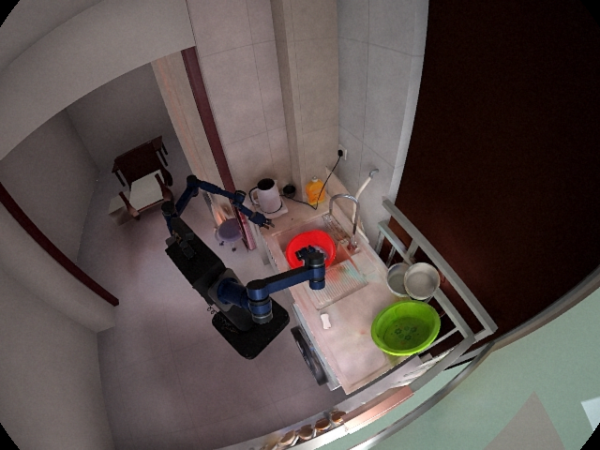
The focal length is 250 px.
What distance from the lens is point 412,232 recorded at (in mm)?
1231

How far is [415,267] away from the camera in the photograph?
1.259 meters

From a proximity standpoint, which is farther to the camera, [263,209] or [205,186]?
[263,209]

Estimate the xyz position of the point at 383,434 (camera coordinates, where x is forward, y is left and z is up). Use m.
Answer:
(0.744, -0.357, -0.891)

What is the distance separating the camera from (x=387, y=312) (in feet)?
4.169

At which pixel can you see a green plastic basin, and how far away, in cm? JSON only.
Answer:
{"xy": [410, 322], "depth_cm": 120.4}

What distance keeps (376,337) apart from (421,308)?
0.305m

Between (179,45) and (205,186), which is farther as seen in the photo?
(205,186)

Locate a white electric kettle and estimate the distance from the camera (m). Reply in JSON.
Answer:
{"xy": [266, 195], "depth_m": 1.705}

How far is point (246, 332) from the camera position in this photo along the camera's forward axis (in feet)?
5.932

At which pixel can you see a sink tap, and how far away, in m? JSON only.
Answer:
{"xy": [353, 199], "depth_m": 1.318}

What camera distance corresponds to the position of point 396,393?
85.7 centimetres

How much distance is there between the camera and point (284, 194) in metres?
1.954

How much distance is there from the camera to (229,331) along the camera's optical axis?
1828mm

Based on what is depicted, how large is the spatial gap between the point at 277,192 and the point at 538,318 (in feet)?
5.650

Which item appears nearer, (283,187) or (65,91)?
(65,91)

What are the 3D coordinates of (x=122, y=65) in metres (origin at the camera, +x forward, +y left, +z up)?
(0.857, 0.919, 0.827)

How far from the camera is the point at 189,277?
1.018 m

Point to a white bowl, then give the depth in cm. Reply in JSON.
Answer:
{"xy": [428, 279], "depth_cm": 124.1}

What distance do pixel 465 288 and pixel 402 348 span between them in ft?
1.429

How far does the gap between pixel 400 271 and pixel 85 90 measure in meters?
2.099
